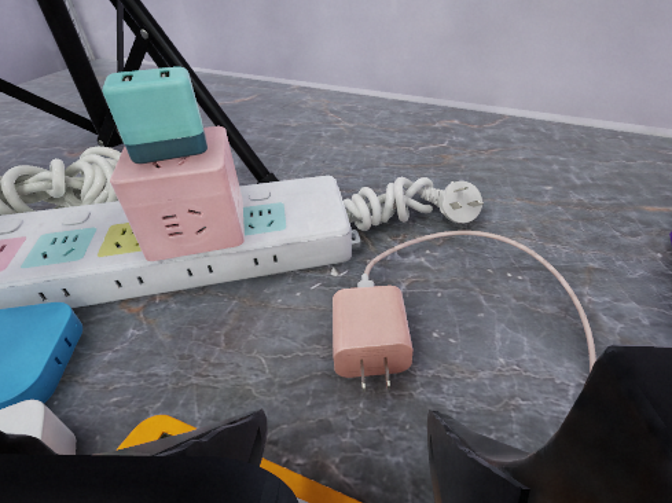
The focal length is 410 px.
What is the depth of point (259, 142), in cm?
44.9
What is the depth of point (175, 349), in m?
0.238
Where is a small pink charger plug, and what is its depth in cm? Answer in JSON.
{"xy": [377, 327], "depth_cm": 21.9}
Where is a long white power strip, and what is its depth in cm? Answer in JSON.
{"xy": [70, 257], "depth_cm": 25.5}
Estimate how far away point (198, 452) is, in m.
0.089
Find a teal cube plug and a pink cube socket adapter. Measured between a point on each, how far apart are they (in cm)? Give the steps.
Teal cube plug: at (146, 124), depth ≈ 21.7 cm
Pink cube socket adapter: at (176, 208), depth ≈ 23.5 cm
Offset across the image ≈ 4.5 cm
Depth offset = 23.5 − 21.7 = 1.8 cm
Straight-line distance = √(offset across the image² + depth offset²) = √(4.5² + 1.8²) = 4.8 cm
